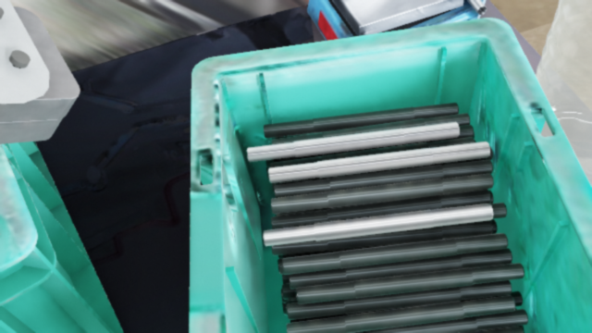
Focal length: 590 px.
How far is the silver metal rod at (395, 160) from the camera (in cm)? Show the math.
Actual size ≈ 13.5 cm
Edges: (268, 175), (490, 149)
Size in the image = √((490 − 268)² + (175 − 149)²) = 224 px
Depth = focal length × actual size / size in the image = 590 × 13.5 / 224 = 35.6 cm
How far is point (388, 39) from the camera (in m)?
0.38
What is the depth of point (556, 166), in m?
0.31
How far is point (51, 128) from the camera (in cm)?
19.8
